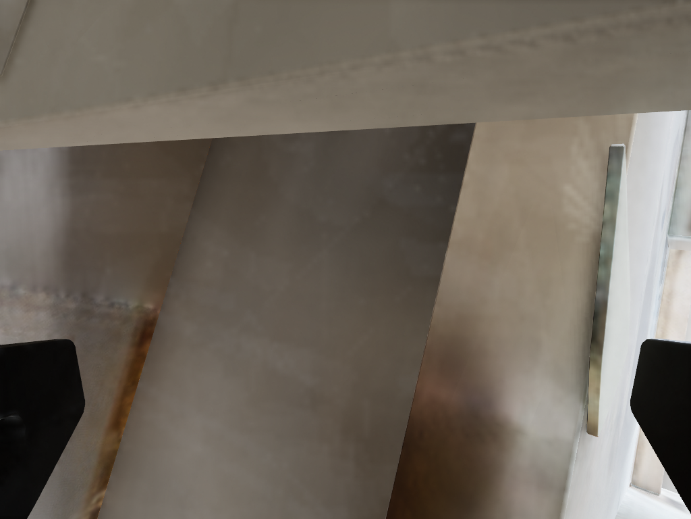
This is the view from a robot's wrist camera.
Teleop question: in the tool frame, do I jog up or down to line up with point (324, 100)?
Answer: Move the gripper up.
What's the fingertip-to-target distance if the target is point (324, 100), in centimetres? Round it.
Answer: 5 centimetres in a straight line.
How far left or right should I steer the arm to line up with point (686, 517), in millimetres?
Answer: 189 millimetres to the right.
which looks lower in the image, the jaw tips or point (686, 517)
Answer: Point (686, 517) is lower in the image.
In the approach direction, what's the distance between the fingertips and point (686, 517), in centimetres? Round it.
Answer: 13 centimetres forward.
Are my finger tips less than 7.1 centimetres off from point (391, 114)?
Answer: yes
